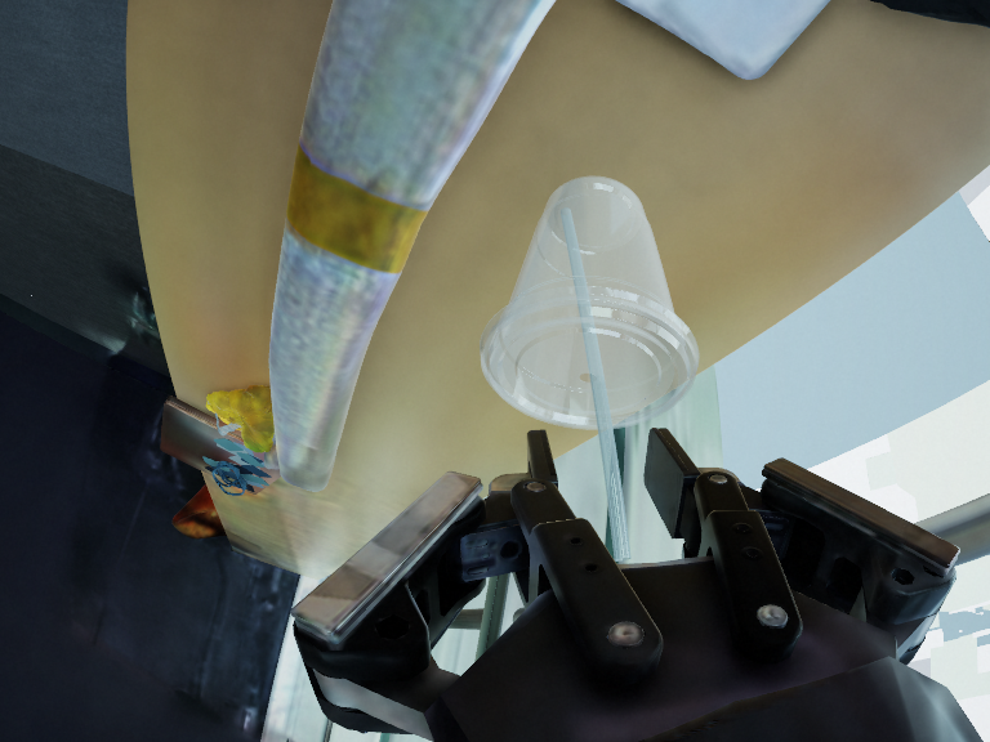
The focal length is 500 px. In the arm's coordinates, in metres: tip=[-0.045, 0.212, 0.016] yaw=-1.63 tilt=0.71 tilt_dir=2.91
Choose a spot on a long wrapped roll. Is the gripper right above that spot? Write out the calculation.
Long wrapped roll: pixel (418, 83)
Where the gripper would land: (603, 355)
Offset right in the image ≈ -0.072 m
Offset up in the image ≈ 0.092 m
Image right, in the arm's axes = (cos(yaw), sin(yaw)) = (cos(-1.63), sin(-1.63)) = (-0.059, -0.998)
Image up, in the arm's axes = (-sin(yaw), cos(yaw)) = (0.998, -0.059)
Move = offset right × image right + offset up × image up = -0.072 × (-0.059, -0.998) + 0.092 × (0.998, -0.059) = (0.096, 0.066) m
New position = tip + move = (-0.045, 0.212) + (0.096, 0.066) = (0.051, 0.278) m
Length of the move = √(0.096² + 0.066²) = 0.116 m
Lined up (within 0.02 m)? 0.116 ≥ 0.02, so no
